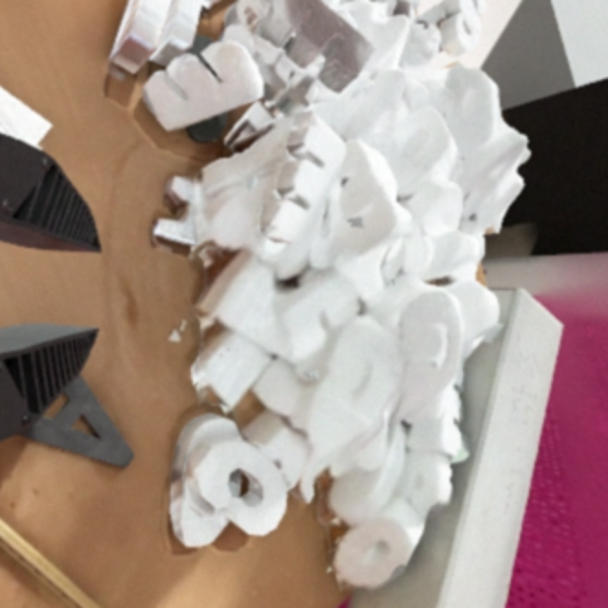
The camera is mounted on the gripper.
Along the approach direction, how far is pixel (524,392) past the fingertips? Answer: Approximately 0.210 metres.
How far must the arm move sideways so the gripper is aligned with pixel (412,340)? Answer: Right: 0.142 metres.
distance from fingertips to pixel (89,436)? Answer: Approximately 0.099 metres.
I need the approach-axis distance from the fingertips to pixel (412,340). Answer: Approximately 0.118 metres.
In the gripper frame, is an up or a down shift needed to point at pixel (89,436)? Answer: Down.
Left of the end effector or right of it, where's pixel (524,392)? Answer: Right.
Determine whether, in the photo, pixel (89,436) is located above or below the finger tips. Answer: Below.
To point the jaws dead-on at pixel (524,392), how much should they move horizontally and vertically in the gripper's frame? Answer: Right: 0.232 metres; down: 0.070 metres.
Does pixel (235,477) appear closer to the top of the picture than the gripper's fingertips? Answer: No.
